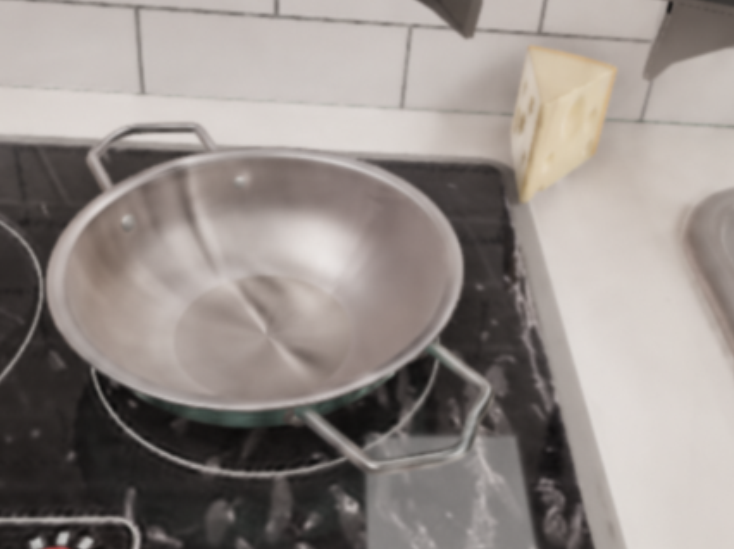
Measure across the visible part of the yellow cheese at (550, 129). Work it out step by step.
Real span ~ 3.3 cm
Edge pixels: (513, 120), (597, 141)
Apparent span = sqrt((597 - 513)**2 + (141 - 120)**2) = 87 px
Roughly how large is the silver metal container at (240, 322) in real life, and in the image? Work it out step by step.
Real span ~ 9.7 cm
Edge pixels: (67, 226), (435, 338)
Apparent span = sqrt((435 - 67)**2 + (338 - 226)**2) = 385 px
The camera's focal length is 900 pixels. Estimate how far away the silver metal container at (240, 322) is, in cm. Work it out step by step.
Depth = focal length * real span / apparent span = 900 * 9.7 / 385 = 22.7 cm
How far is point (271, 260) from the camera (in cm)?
26.3
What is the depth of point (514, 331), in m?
0.255
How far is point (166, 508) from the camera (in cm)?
19.6
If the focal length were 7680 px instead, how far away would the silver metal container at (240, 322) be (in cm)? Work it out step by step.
Depth = focal length * real span / apparent span = 7680 * 9.7 / 385 = 193.5 cm
